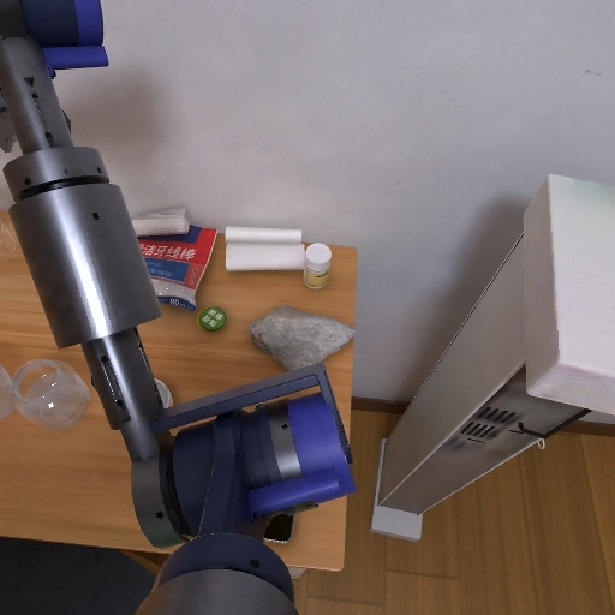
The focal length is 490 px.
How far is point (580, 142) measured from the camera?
60.9cm

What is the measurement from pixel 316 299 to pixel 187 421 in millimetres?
446

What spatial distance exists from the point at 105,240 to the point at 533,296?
388mm

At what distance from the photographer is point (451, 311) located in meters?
0.966

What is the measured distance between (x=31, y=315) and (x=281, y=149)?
435 millimetres

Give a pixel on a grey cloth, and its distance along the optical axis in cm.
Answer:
(287, 330), 69.1 cm

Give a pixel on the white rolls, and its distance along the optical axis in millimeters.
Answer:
(254, 261), 752 millimeters

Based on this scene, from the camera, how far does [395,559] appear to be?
1.247 m

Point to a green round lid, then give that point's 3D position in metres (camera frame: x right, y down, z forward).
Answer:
(210, 316), at (-0.142, 0.013, 0.717)

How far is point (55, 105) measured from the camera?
1.051ft

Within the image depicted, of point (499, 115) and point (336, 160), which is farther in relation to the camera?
point (336, 160)

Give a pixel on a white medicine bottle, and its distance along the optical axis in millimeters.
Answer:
(318, 279), 742 millimeters

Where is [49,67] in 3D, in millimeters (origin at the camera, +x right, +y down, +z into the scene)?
(-172, -160, 327)

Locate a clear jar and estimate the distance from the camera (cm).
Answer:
(46, 396), 56.6 cm

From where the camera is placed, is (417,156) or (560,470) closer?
(417,156)

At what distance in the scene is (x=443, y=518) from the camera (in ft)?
4.281

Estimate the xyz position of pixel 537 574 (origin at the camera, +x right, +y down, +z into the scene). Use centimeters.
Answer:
(58.7, 68.2, 124.7)

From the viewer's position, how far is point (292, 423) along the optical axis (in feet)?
1.063

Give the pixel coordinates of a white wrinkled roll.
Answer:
[159,221]

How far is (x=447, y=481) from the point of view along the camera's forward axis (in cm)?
93.1

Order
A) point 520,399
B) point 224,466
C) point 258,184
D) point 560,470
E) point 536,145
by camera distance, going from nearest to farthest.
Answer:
point 224,466
point 520,399
point 536,145
point 258,184
point 560,470

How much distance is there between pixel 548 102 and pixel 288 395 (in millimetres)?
483

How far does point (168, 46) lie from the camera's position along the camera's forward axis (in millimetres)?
551
